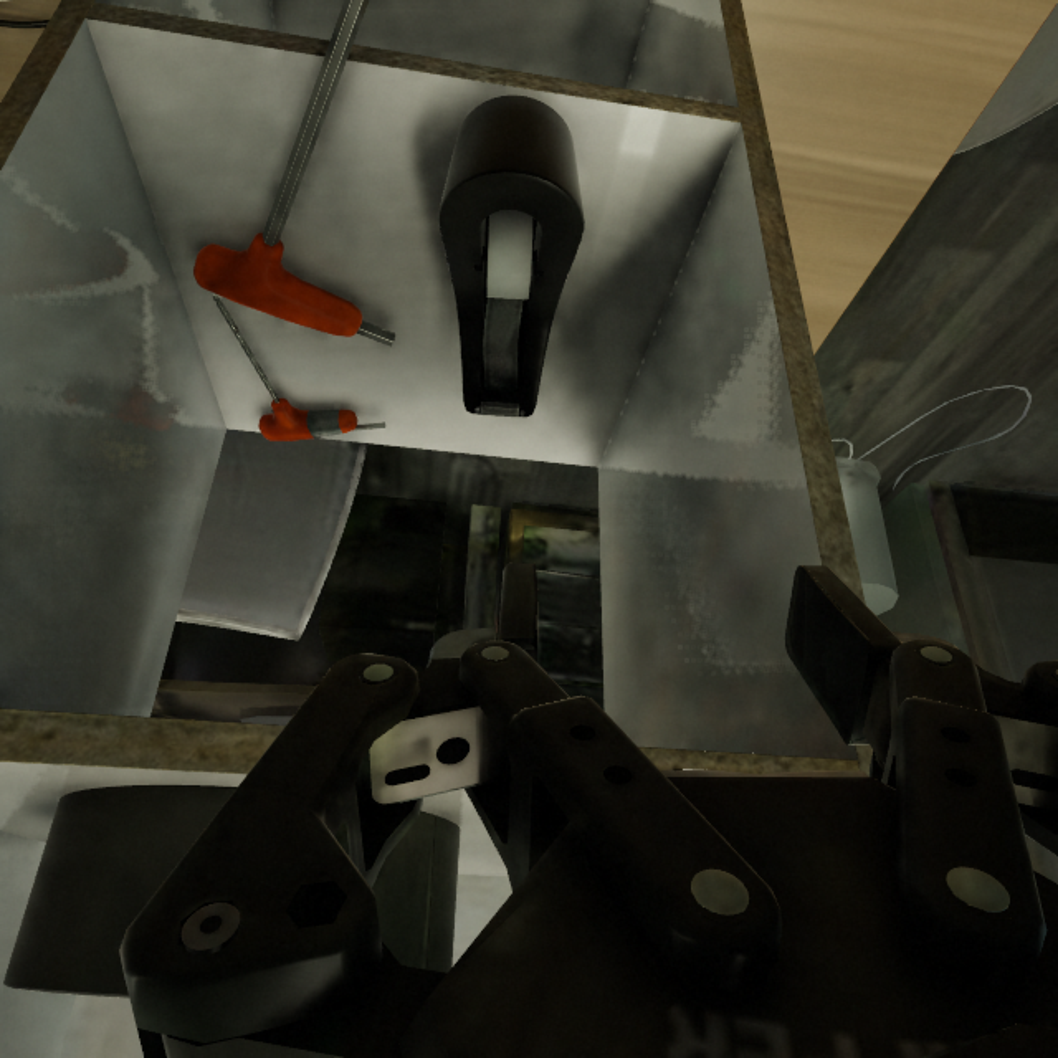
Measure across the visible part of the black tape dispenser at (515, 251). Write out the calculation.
Real size ≈ 15.5 cm
Edge pixels: (495, 97), (536, 404)
Size in the image = √((536 - 495)² + (404 - 97)²) = 310 px
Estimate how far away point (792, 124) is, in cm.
67.7
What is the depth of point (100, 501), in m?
0.370
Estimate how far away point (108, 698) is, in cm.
40.1
